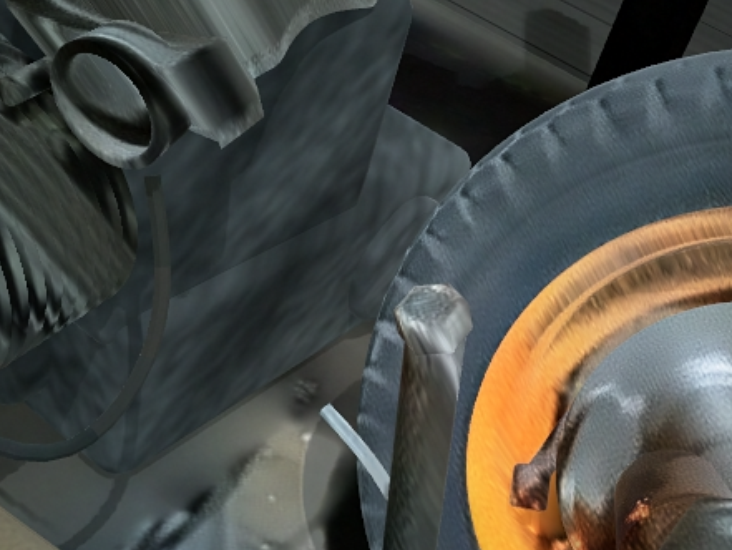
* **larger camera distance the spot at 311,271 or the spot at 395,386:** the spot at 311,271
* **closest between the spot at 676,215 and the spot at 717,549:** the spot at 717,549
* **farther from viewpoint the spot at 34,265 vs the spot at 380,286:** the spot at 380,286
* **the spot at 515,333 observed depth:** 45.2 cm
